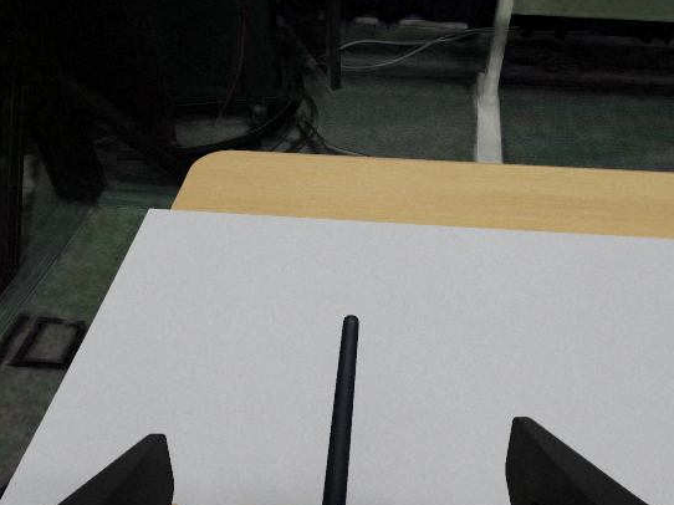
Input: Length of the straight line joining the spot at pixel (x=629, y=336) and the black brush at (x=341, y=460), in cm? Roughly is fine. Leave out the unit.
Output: 20
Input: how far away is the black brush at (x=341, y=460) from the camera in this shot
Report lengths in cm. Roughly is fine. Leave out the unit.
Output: 14
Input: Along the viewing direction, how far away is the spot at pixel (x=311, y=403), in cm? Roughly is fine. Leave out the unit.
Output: 26
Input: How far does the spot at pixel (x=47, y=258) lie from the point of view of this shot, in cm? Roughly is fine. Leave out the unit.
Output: 124
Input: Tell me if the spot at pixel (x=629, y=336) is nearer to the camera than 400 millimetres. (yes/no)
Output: yes
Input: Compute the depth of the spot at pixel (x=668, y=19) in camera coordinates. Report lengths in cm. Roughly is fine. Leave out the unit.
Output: 147
